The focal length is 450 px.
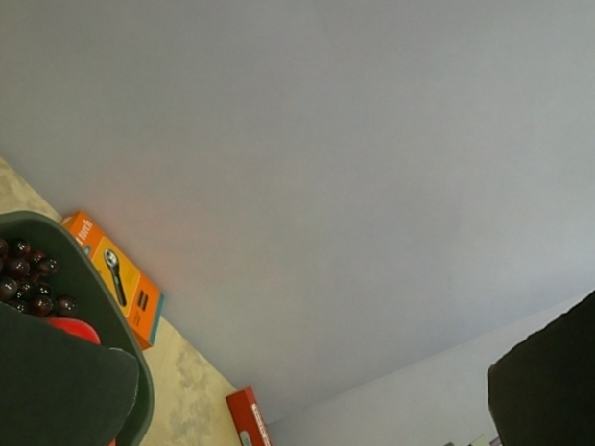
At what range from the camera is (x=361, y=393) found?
2.885 ft

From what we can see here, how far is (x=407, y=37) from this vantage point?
51.8 cm

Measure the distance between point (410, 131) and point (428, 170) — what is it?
70mm

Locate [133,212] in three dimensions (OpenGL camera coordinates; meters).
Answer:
(-0.211, 0.015, -0.624)

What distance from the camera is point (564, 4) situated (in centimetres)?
50.6

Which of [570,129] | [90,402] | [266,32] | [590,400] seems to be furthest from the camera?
[570,129]

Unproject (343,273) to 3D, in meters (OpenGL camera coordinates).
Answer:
(0.076, -0.082, -0.720)

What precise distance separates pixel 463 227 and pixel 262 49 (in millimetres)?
405

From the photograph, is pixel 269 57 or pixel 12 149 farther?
pixel 12 149

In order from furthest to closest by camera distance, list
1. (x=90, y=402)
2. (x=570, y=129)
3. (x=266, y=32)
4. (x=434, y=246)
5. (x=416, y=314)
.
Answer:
(x=416, y=314)
(x=434, y=246)
(x=570, y=129)
(x=266, y=32)
(x=90, y=402)

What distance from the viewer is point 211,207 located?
2.067 feet

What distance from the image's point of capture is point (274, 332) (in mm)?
781

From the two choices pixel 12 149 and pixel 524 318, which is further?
pixel 524 318

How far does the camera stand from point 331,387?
88.6cm

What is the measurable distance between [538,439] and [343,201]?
1.881 feet

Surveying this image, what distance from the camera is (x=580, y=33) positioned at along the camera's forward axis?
52.6 cm

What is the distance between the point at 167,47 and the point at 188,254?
28.8 centimetres

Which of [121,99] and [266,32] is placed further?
[121,99]

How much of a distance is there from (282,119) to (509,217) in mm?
397

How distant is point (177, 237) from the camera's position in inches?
25.70

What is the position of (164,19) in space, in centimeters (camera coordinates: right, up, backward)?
(-13.8, 21.6, -49.4)

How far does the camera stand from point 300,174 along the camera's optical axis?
2.006 feet

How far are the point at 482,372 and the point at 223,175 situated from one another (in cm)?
58.3
